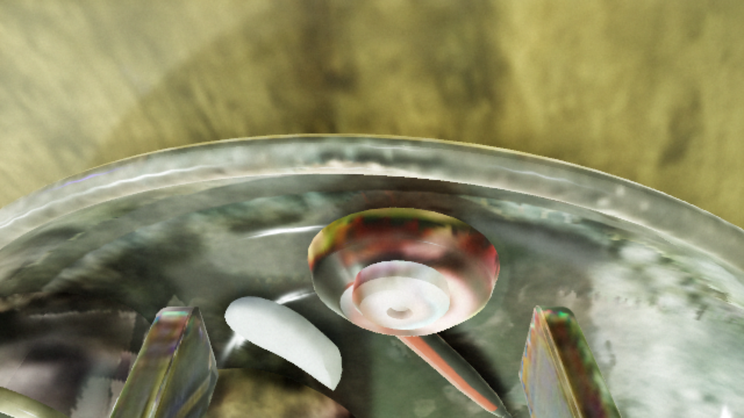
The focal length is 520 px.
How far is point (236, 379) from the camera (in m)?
0.183
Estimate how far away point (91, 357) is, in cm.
14.3
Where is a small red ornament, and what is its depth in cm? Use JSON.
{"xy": [401, 293], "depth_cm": 10.9}
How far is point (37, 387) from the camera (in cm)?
12.8
